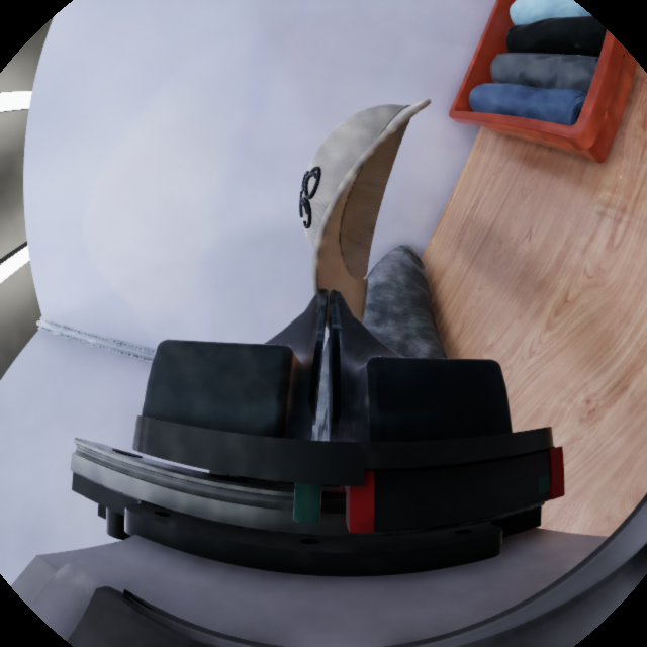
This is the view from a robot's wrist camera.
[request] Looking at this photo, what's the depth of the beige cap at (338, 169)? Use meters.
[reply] Approximately 0.167 m.
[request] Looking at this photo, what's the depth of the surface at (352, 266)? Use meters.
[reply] Approximately 0.316 m.
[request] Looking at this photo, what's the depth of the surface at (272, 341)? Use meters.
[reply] Approximately 0.079 m.
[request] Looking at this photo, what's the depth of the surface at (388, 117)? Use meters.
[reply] Approximately 0.161 m.
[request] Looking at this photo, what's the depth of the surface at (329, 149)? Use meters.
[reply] Approximately 0.172 m.
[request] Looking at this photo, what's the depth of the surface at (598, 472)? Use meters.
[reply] Approximately 0.142 m.
